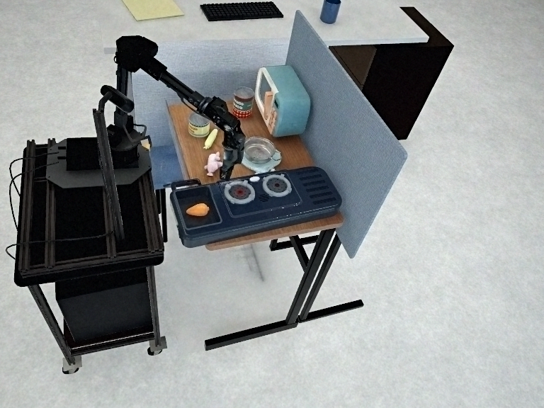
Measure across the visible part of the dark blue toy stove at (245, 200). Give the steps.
Real size ≈ 46.5 cm
Opposite edges: (173, 217), (332, 181)
Size in the image = √((332 − 173)² + (217 − 181)²) = 163 px
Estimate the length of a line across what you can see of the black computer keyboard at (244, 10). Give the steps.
Real size ≈ 35.7 cm
Opposite edges: (203, 12), (279, 9)
Size in the image = √((279 − 203)² + (12 − 9)²) = 76 px
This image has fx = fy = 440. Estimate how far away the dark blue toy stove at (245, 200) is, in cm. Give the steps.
Distance from the camera = focal length × real size ÷ size in the image = 440 × 46.5 ÷ 163 = 125.5 cm
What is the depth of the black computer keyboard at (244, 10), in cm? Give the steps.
Distance from the camera = focal length × real size ÷ size in the image = 440 × 35.7 ÷ 76 = 206.7 cm
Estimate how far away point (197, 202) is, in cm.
118.7
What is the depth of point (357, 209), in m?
1.219
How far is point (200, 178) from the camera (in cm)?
126.1
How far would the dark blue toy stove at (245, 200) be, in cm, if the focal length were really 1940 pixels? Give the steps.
Distance from the camera = focal length × real size ÷ size in the image = 1940 × 46.5 ÷ 163 = 553.4 cm
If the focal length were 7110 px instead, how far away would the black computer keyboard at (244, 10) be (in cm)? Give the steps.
Distance from the camera = focal length × real size ÷ size in the image = 7110 × 35.7 ÷ 76 = 3339.8 cm
